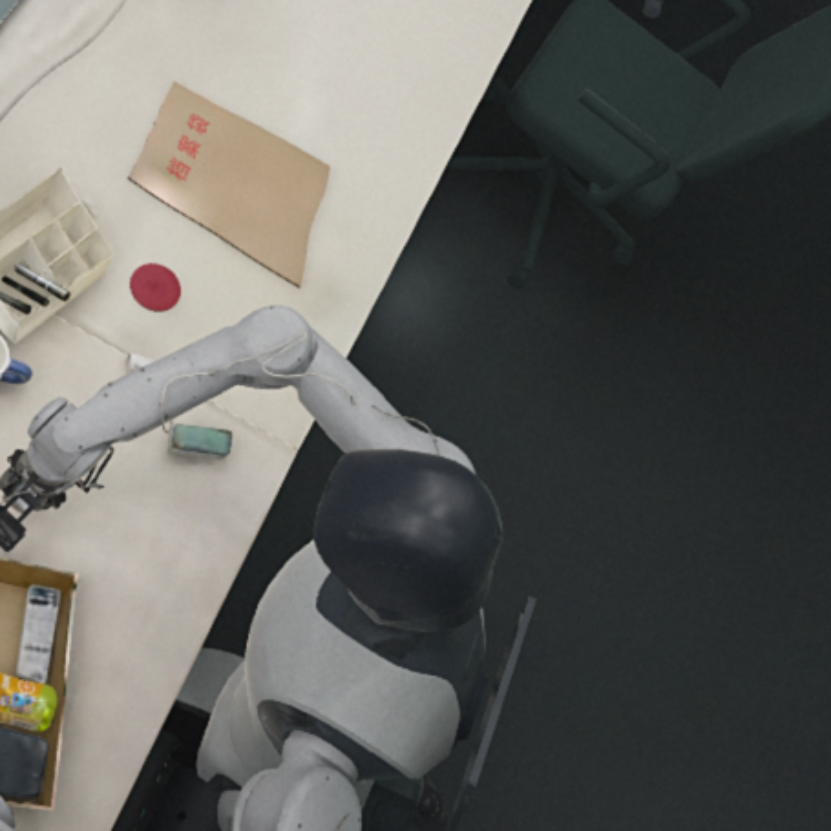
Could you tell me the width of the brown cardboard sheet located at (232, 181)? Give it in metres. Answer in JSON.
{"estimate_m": 0.34}
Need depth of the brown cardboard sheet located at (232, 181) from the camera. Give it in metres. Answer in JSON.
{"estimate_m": 2.88}
